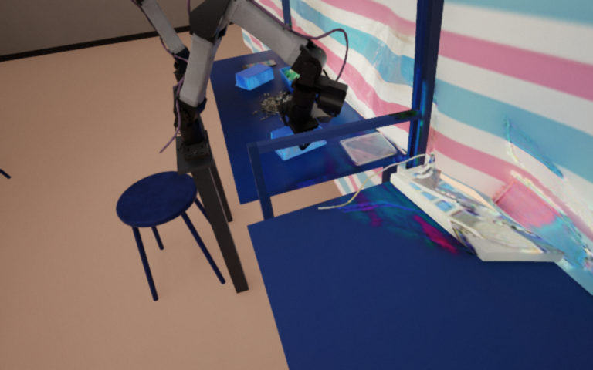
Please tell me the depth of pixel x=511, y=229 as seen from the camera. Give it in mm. 652
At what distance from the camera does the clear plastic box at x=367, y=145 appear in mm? 955
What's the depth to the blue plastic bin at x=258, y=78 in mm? 1359
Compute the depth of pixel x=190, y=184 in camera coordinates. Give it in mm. 1363
